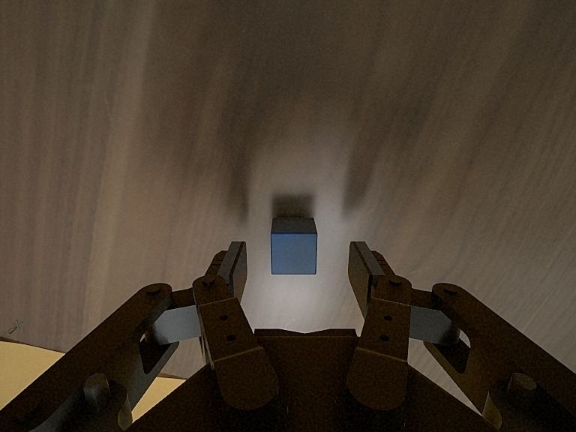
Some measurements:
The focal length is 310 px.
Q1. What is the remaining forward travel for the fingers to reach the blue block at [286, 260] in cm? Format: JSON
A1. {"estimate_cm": 0.8}

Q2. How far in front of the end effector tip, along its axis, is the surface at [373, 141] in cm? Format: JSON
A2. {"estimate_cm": 3.4}

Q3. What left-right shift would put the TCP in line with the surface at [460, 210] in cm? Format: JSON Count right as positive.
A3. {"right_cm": 9.9}

